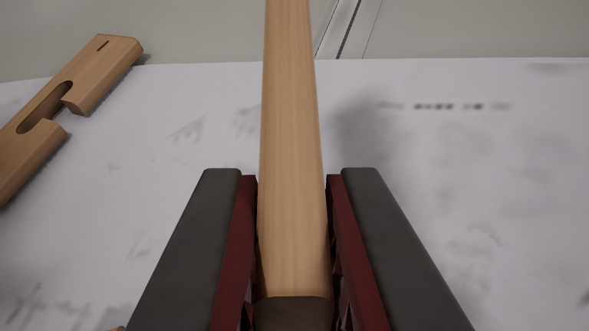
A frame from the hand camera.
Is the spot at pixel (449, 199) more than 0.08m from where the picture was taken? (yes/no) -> Yes.
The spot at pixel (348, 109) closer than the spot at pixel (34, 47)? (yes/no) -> Yes.
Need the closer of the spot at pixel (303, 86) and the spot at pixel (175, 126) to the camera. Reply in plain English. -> Checking the spot at pixel (303, 86) against the spot at pixel (175, 126), the one with less depth is the spot at pixel (303, 86).
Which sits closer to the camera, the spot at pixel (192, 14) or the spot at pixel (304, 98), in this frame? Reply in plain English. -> In the comparison between the spot at pixel (192, 14) and the spot at pixel (304, 98), the closer to the camera is the spot at pixel (304, 98).
